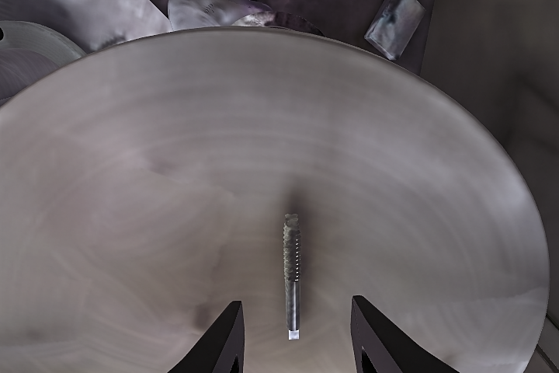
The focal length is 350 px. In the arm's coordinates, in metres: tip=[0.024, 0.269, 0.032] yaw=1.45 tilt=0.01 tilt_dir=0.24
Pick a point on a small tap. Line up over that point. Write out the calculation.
Small tap: pixel (289, 256)
Where the gripper would land: (295, 288)
Gap right in the image ≈ -0.002 m
Gap up in the image ≈ 0.014 m
Image right, in the arm's axes = (cos(yaw), sin(yaw)) = (cos(1.45), sin(1.45)) = (0.121, 0.993)
Image up, in the arm's axes = (-sin(yaw), cos(yaw)) = (-0.993, 0.121)
Move = gap right × image right + gap up × image up = -0.002 × (0.121, 0.993) + 0.014 × (-0.993, 0.121) = (-0.014, 0.000) m
Target = tip + move = (0.024, 0.269) + (-0.014, 0.000) = (0.010, 0.269) m
Distance to move = √((-0.014)² + 0.000²) = 0.014 m
Lined up before moving (within 0.02 m)? 0.014 < 0.02, so yes
